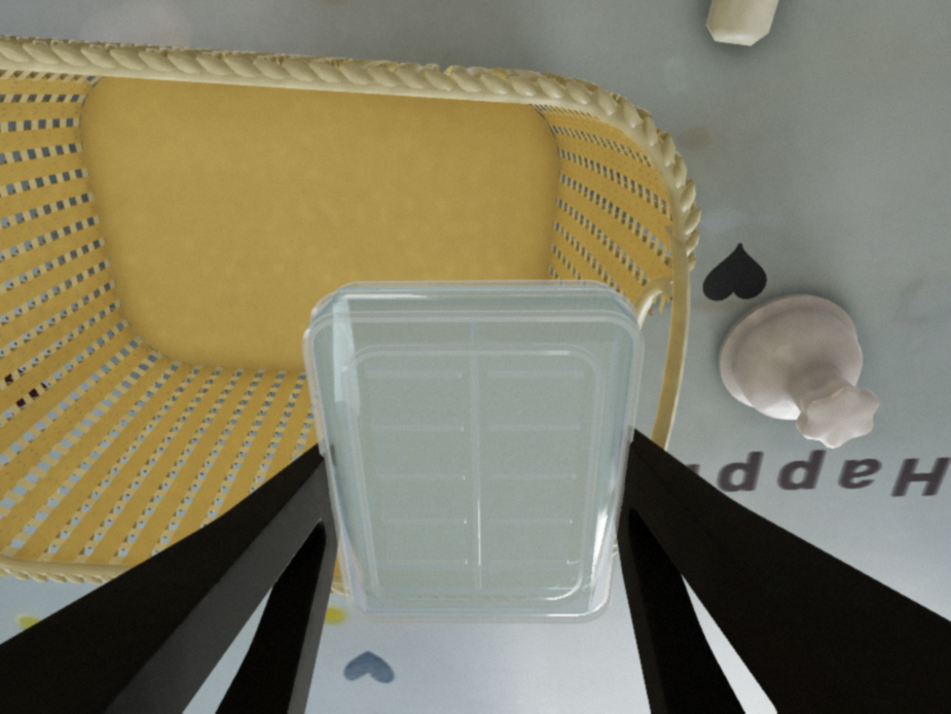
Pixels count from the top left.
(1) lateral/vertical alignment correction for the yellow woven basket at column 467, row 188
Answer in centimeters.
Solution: left by 0.4; up by 2.0
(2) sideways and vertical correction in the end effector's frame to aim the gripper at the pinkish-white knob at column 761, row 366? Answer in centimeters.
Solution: right by 10.4; down by 4.3
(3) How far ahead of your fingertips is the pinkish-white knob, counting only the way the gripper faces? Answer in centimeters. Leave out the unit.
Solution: 9.7
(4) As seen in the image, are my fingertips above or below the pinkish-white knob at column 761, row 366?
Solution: below
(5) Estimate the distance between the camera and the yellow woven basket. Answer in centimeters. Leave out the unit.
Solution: 20.6
